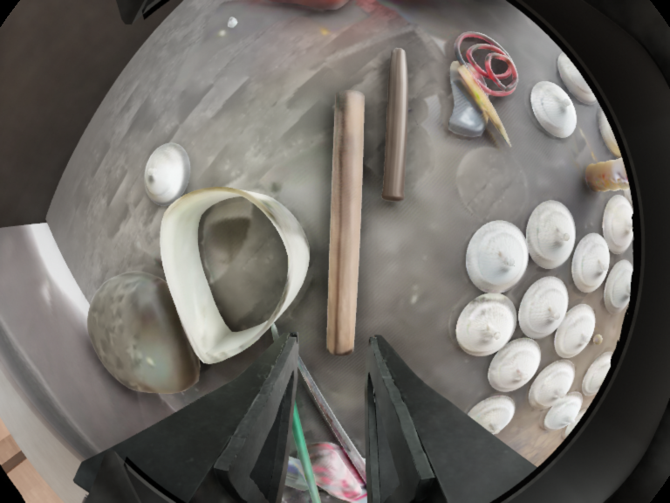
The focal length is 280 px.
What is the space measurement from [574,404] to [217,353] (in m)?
0.188

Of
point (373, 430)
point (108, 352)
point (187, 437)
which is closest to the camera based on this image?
point (187, 437)

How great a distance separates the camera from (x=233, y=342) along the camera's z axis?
10.2cm

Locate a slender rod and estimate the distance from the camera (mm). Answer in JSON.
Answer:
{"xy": [394, 131], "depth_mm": 93}

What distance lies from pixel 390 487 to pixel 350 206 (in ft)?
0.307

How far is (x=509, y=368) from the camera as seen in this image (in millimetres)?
101

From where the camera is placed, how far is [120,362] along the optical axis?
9.8 cm

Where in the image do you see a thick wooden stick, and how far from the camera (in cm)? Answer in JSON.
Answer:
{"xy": [343, 196], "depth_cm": 9.5}

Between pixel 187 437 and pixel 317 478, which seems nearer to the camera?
pixel 187 437

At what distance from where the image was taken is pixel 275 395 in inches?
2.30

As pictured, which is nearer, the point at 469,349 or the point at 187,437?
the point at 187,437

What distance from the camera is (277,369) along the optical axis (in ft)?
0.218

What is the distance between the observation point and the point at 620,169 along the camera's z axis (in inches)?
2.60

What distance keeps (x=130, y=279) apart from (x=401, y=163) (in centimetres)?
12.6

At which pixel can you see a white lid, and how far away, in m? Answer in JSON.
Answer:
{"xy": [552, 245], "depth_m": 0.091}

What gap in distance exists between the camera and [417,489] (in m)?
0.031

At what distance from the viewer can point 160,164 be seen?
0.105 m

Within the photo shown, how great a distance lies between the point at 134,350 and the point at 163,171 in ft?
0.269

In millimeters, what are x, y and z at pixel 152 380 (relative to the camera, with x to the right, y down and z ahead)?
(-84, 59, 99)

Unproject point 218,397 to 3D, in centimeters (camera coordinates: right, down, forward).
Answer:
(-2.5, 3.1, 5.0)
